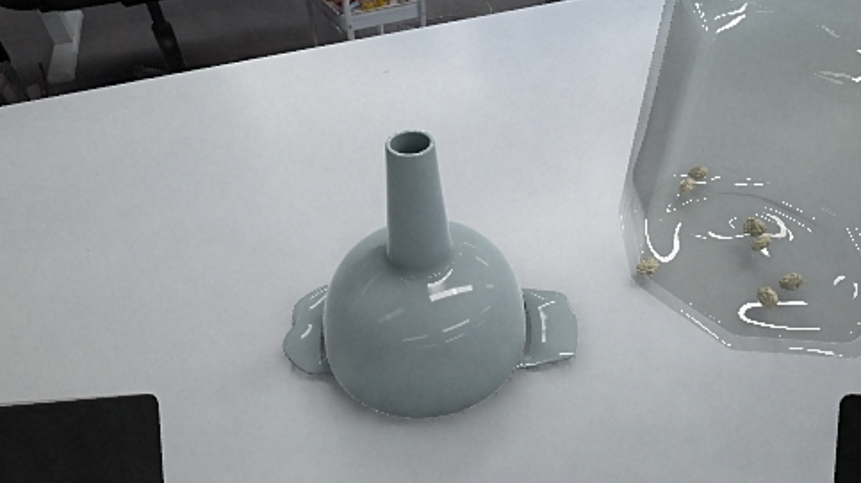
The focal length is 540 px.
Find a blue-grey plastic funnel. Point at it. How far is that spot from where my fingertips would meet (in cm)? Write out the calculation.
Where the fingertips would meet: pixel (498, 443), depth ≈ 7.2 cm
Blue-grey plastic funnel: pixel (418, 309), depth ≈ 17.6 cm
Forward = object depth − fingertip depth = 17.6 − 7.2 = 10.4 cm
Right of the fingertips ≈ -2.3 cm
Down from the fingertips ≈ 0.0 cm
Distance = √(forward² + right² + down²) = √(10.4² + (-2.3)² + 0.0²) = 10.7 cm
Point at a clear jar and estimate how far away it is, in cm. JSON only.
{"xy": [781, 132], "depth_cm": 15.7}
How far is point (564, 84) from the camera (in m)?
0.375
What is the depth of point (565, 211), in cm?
27.3
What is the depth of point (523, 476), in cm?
17.4
